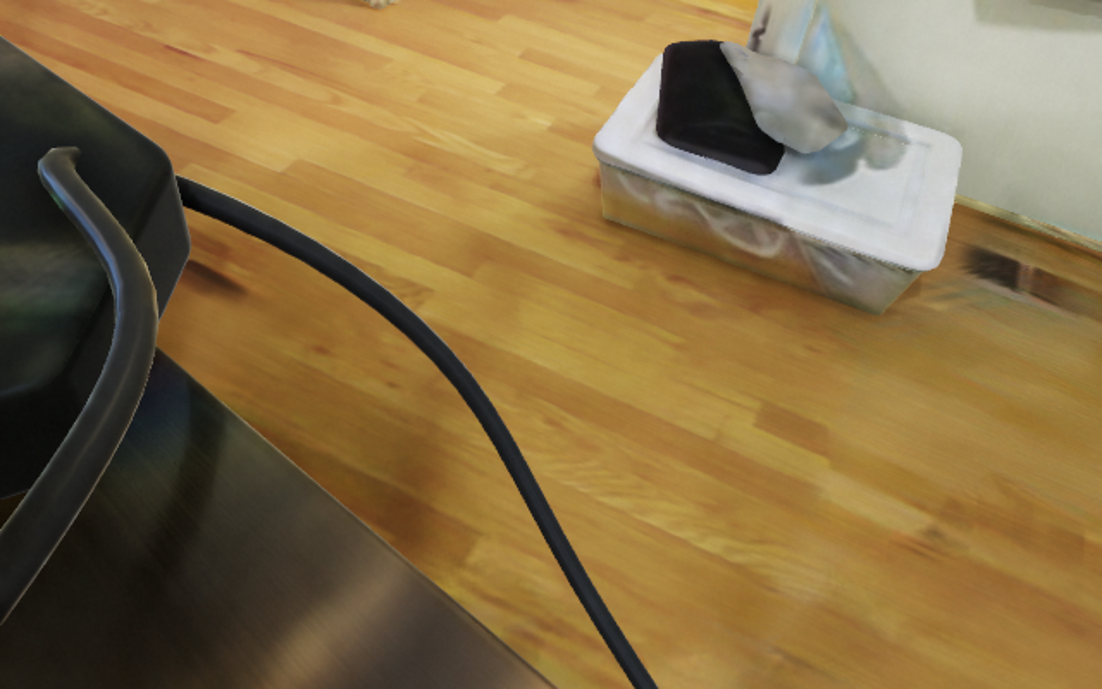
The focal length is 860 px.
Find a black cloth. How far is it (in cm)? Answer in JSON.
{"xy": [717, 102], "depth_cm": 146.8}
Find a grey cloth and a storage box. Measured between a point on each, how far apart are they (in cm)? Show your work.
Grey cloth: pixel (787, 111), depth ≈ 147.3 cm
Storage box: pixel (773, 254), depth ≈ 138.9 cm
Offset in the image plane ≈ 25.7 cm
Depth offset = 147.3 - 138.9 = 8.4 cm
Straight-line distance = √(offset in the image plane² + depth offset²) = √(25.7² + 8.4²) = 27.0 cm
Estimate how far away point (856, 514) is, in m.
1.122
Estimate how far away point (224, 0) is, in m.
1.917
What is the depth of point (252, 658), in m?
0.146
